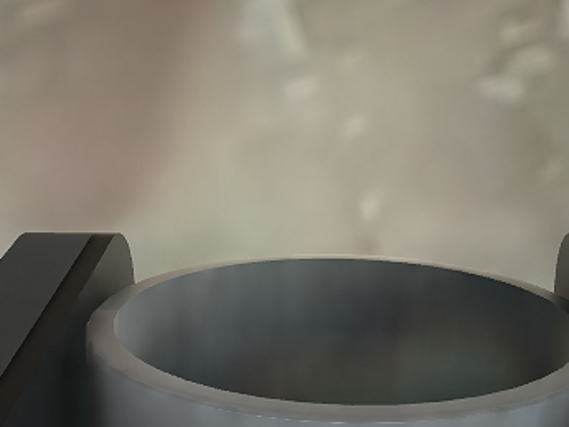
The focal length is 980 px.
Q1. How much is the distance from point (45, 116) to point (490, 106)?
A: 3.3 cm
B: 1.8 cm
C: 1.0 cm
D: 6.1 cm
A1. D

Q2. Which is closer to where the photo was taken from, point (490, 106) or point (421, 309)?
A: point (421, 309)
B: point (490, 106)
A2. A

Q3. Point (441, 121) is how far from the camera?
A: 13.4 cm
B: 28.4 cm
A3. A

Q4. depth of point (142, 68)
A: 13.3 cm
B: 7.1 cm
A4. A

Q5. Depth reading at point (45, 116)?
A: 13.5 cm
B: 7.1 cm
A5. A

